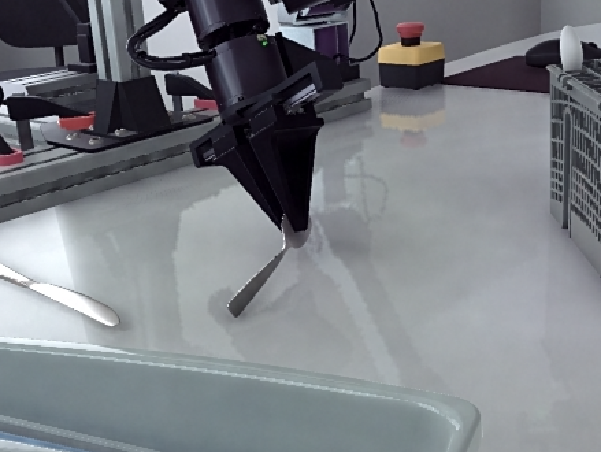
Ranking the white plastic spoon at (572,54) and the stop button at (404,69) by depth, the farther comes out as the stop button.
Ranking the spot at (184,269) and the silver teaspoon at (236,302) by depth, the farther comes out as the spot at (184,269).
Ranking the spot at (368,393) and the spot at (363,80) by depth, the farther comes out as the spot at (363,80).
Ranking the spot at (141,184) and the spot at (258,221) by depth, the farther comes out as the spot at (141,184).
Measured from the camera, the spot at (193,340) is 551 mm away.
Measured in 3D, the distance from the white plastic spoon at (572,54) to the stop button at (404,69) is 601 mm.
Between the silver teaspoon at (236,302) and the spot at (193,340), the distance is 42 mm.
